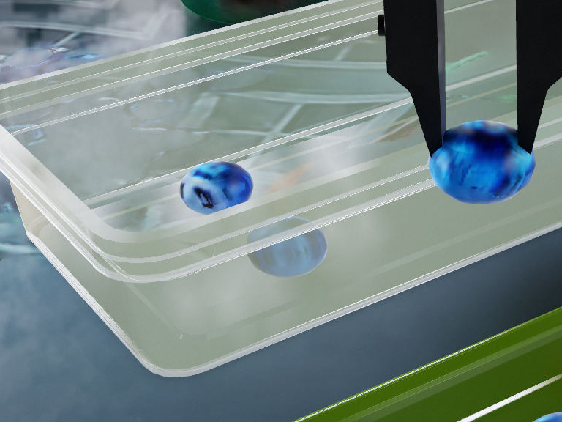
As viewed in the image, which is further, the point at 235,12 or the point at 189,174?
the point at 235,12

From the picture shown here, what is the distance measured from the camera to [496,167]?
0.278 meters

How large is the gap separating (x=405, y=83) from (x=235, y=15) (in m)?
0.401

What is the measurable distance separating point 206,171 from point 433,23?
0.182m

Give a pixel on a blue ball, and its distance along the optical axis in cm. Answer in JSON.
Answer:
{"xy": [478, 150], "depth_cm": 28.0}

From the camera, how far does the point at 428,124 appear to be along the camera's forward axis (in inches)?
11.16

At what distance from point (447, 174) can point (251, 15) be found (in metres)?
0.395

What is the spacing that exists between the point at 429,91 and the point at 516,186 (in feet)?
0.107

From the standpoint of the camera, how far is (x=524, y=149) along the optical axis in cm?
28.3

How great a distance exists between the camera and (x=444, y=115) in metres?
0.292

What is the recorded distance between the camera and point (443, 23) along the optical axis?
0.285 metres

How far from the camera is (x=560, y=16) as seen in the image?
0.854ft

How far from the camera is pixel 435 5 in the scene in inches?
10.44

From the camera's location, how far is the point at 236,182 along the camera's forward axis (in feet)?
1.419

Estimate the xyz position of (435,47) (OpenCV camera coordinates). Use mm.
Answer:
(37, -39, 270)

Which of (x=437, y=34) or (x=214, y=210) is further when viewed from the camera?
(x=214, y=210)

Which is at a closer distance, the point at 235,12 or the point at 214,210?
the point at 214,210

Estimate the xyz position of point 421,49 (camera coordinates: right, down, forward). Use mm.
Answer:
(34, -39, 271)
